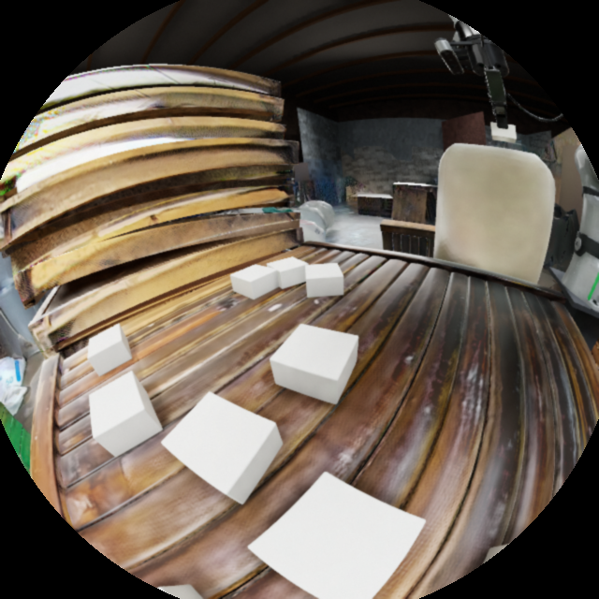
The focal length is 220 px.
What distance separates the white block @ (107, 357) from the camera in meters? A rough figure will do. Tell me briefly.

Roughly 0.16 m.

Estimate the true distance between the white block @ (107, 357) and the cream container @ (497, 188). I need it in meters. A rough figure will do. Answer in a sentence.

My estimate is 0.56 m.

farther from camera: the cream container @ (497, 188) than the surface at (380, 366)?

Yes

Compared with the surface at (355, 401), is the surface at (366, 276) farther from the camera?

Yes

